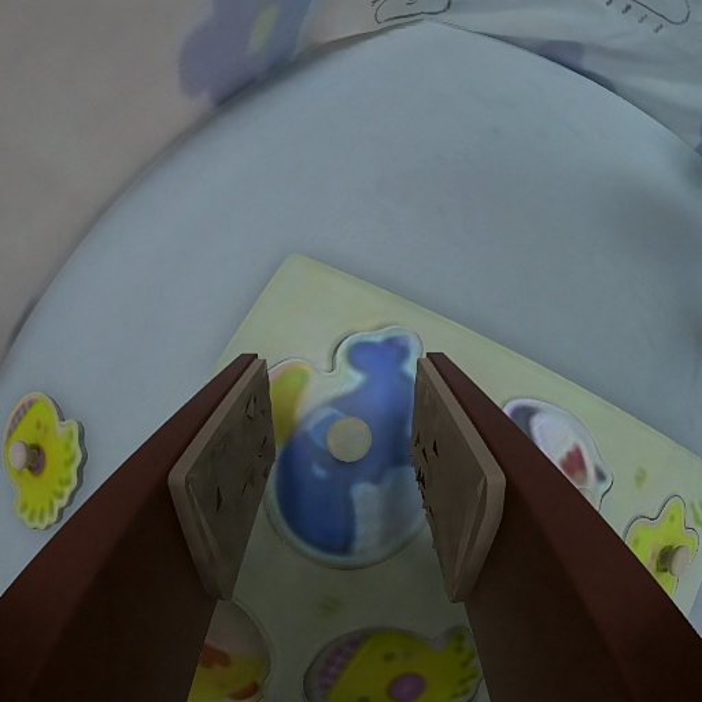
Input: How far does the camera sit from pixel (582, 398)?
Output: Close to 10.3 centimeters.
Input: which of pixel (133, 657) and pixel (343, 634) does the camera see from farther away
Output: pixel (343, 634)
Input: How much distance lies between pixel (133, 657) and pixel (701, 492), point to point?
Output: It's about 18.6 centimeters.
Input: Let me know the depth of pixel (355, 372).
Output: 10.7 centimeters or so.
